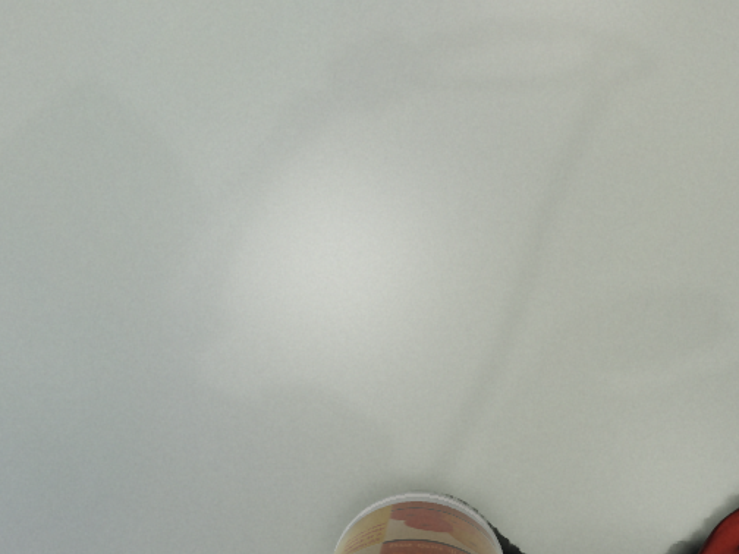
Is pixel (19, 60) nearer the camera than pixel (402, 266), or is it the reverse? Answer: Pixel (402, 266).
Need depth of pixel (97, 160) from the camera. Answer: 20.1 cm.
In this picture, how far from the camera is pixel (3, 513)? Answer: 19.0 cm.
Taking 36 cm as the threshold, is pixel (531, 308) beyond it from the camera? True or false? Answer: False.
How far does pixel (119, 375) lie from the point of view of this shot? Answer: 19.0 cm.
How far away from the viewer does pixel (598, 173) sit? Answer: 17.9 cm.
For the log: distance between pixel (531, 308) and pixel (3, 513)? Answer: 21.9 cm.
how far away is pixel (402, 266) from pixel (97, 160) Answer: 12.3 cm.
